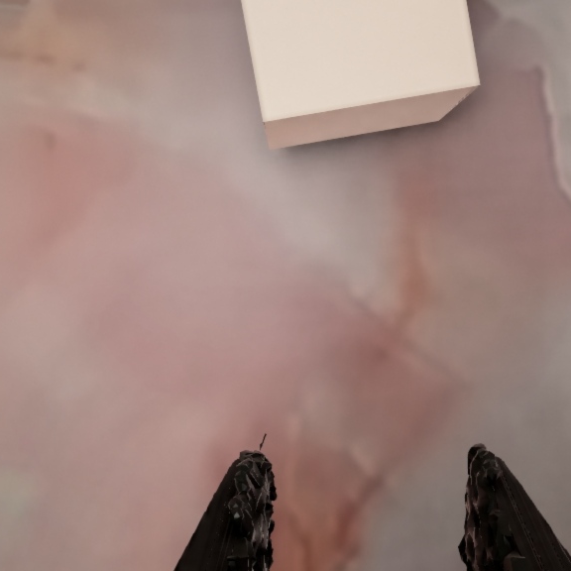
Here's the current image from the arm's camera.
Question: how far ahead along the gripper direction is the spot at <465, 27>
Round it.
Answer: 3 inches

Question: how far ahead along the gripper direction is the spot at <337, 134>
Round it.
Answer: 3 inches

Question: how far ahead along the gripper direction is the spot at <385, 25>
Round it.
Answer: 3 inches

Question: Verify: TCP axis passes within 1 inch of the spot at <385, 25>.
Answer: no

